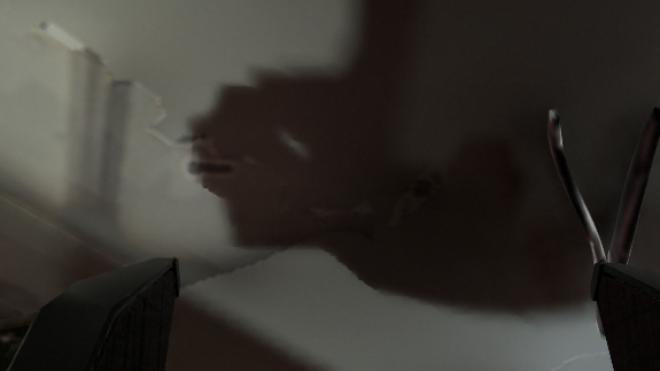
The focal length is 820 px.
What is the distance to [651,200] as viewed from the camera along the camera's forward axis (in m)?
0.174

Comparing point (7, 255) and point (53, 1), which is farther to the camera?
point (7, 255)

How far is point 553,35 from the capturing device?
0.143 m

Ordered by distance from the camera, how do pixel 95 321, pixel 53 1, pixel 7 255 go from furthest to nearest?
1. pixel 7 255
2. pixel 53 1
3. pixel 95 321

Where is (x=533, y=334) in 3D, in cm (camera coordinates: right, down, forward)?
(5.0, 3.7, 20.8)

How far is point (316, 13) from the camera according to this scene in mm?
138

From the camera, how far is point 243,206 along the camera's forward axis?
0.172 meters

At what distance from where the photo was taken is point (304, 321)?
201mm

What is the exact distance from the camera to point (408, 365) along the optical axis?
21.7 centimetres

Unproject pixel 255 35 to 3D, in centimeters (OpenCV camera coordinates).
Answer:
(-1.3, -2.6, 14.1)

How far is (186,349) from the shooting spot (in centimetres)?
20.9

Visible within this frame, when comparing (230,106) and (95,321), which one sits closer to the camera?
(95,321)

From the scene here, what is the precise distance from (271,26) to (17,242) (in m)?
0.080

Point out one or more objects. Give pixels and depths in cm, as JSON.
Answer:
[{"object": "metal tweezers", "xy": [652, 138], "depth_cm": 15.4}]

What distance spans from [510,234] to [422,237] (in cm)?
1.9

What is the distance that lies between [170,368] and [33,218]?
62 millimetres

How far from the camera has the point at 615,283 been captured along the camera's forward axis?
0.102 metres

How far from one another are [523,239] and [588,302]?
3.0cm
